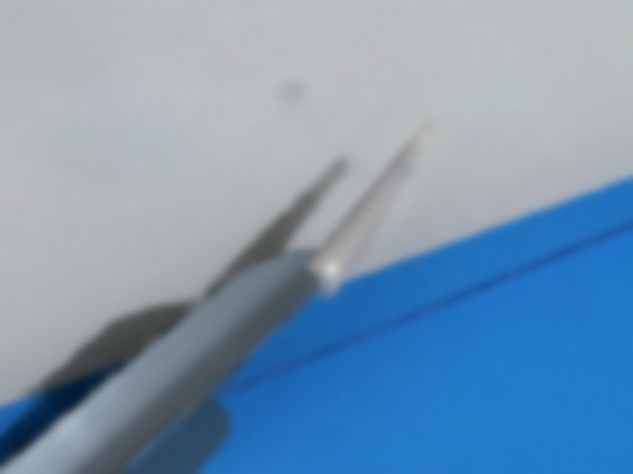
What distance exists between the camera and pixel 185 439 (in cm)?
33.7

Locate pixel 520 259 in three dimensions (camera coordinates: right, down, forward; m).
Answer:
(0.017, 0.002, 0.361)

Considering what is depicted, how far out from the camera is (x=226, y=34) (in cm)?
36.6

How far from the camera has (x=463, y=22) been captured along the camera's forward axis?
1.239 ft

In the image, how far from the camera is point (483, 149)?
371 millimetres

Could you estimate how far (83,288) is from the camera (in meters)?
0.35

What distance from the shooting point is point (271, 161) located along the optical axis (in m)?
0.36

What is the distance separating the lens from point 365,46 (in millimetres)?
371

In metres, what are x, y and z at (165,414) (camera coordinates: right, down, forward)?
(-0.011, 0.013, 0.325)

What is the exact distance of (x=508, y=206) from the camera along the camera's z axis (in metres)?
0.37

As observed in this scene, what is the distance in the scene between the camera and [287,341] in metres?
0.35
